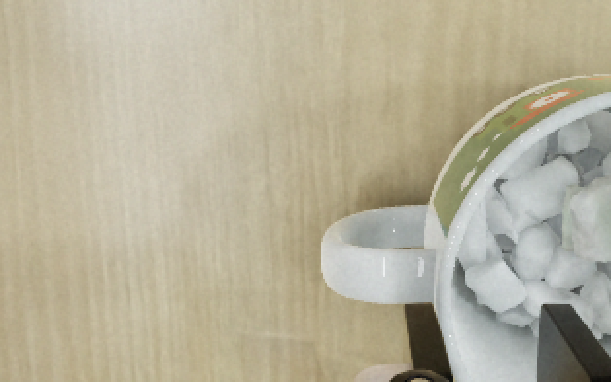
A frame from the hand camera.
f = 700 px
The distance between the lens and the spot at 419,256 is 8.2 inches.
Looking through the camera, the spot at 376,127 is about 10.9 inches away.
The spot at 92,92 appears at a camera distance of 11.1 inches.
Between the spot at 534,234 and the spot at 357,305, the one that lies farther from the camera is the spot at 357,305.
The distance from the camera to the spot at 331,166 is 11.1 inches.
